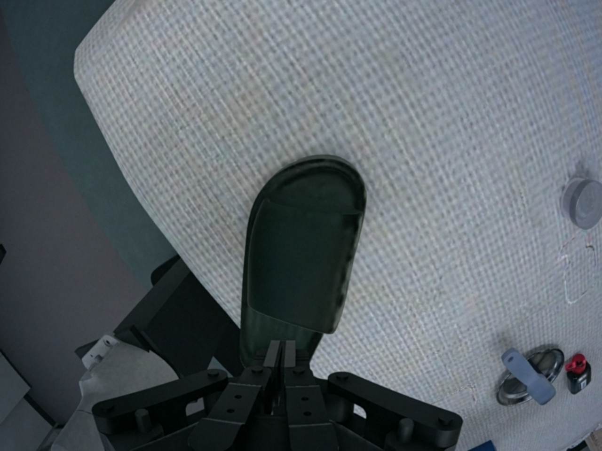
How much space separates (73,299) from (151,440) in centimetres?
184.0

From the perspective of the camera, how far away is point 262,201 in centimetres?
28.0

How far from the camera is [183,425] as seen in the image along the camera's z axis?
0.092 m

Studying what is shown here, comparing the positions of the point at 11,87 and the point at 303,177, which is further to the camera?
the point at 11,87

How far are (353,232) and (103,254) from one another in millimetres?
1385

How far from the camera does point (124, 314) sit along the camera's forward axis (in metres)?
1.348

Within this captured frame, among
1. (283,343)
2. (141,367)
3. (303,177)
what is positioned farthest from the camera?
(141,367)

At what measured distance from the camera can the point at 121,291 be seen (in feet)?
4.255

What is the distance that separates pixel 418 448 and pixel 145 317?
492mm

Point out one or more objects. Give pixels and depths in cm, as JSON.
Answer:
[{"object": "dark green slipper", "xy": [289, 294], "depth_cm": 25.6}, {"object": "blue-grey utensil", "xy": [536, 379], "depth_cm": 32.1}]

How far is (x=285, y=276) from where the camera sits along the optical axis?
0.842 feet

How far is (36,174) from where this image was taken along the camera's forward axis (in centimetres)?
112.2

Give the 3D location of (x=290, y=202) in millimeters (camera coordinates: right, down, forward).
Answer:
(-9, -22, 285)

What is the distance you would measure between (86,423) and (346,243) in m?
0.394

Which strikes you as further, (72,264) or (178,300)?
(72,264)

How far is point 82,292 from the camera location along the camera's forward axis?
4.392ft

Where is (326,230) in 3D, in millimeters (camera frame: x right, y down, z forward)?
(22, 4, 256)

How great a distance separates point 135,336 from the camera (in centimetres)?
39.2
